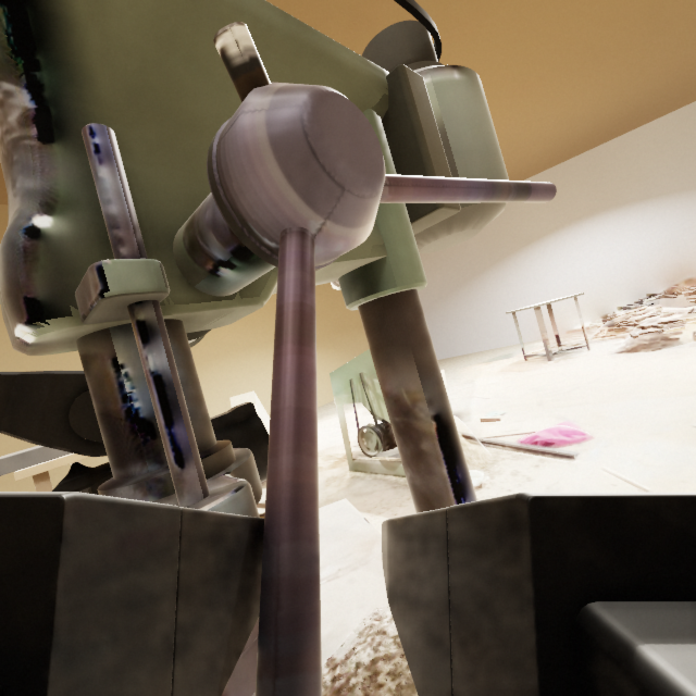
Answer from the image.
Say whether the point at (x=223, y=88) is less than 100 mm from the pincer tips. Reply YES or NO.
NO

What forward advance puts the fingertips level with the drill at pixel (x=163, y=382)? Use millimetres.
Roughly 43 mm

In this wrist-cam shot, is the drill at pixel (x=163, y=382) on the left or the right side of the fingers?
Left

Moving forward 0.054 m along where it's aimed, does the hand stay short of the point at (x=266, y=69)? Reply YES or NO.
YES

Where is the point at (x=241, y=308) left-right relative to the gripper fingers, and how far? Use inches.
2.3 in left

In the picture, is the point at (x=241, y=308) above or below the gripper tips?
Above

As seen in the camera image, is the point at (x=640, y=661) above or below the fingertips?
Below

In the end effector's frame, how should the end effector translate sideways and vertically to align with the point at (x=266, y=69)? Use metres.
0.051 m left; 0.257 m up

